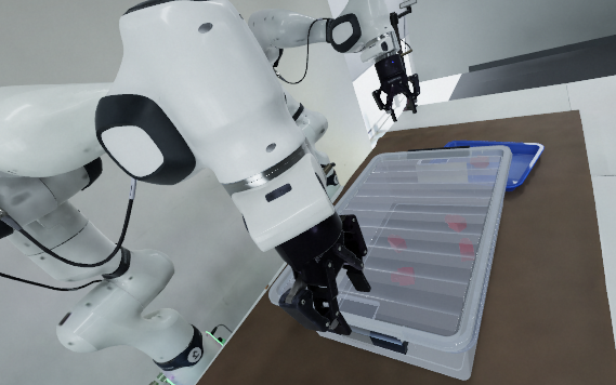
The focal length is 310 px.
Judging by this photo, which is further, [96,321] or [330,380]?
[96,321]

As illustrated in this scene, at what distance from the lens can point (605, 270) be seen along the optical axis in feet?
1.780

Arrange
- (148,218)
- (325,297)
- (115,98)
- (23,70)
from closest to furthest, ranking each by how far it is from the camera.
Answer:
1. (115,98)
2. (325,297)
3. (23,70)
4. (148,218)

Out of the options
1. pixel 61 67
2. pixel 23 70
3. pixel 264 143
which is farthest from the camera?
pixel 61 67

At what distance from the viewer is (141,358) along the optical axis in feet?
3.941

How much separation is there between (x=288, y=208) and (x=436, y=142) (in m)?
1.214

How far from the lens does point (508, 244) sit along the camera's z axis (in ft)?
2.269

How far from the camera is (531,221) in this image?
2.370 ft

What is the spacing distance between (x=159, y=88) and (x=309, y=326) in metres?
0.248

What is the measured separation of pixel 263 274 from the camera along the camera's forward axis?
1.685 m

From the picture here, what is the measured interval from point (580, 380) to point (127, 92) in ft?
2.321

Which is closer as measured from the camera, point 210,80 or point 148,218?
point 210,80

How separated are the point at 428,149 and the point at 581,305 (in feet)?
1.728

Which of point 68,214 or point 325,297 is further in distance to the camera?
point 68,214

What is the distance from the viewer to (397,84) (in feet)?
2.899

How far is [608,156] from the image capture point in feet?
2.635

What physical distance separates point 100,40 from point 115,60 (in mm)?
63

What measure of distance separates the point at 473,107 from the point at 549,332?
3.977 feet

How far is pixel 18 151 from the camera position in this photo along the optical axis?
0.400 meters

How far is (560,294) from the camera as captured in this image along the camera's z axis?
54.1 centimetres

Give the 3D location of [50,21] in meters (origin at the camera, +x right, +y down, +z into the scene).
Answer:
(-0.746, -0.501, 1.078)

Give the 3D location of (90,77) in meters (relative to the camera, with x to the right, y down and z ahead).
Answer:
(-0.687, -0.366, 1.145)

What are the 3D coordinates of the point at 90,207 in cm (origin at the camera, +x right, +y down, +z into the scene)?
(-69.4, 5.5, 111.8)
